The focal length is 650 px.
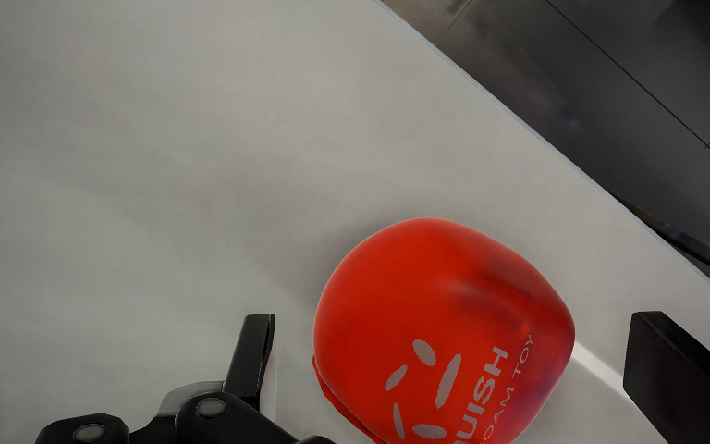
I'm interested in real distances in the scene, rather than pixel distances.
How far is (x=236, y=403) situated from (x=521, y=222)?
102 millimetres

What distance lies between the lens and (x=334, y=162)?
0.175 metres

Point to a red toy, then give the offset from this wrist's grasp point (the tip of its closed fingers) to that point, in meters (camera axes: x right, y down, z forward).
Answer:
(415, 305), offset (-0.010, -0.010, -0.035)

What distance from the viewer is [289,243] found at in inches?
7.11

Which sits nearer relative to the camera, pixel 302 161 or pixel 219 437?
pixel 219 437

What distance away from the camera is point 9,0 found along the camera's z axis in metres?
0.160

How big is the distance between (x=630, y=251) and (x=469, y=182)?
0.052 meters

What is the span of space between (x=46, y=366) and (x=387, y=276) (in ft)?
0.365

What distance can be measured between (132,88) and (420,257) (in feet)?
0.285

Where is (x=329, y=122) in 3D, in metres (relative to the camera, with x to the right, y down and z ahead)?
(-0.007, -0.026, 0.172)

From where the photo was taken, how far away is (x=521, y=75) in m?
1.022

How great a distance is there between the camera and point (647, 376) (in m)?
0.148

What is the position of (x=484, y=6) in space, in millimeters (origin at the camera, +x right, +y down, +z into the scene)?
(197, -328, 991)

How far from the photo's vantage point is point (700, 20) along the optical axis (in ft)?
3.318

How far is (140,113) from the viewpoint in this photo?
169mm

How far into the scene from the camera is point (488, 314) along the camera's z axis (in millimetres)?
135

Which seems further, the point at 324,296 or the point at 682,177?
the point at 682,177

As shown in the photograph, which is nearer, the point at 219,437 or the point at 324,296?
the point at 219,437
